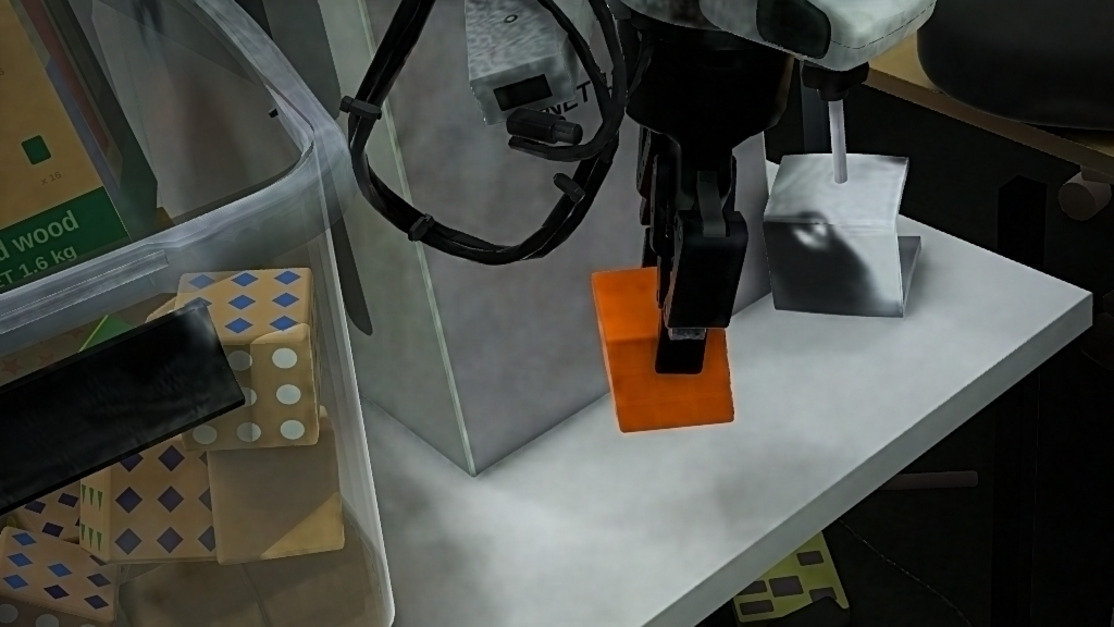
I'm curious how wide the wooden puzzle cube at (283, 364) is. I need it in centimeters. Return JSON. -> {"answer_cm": 2.6}
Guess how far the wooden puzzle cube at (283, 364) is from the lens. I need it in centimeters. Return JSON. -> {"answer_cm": 63.8}
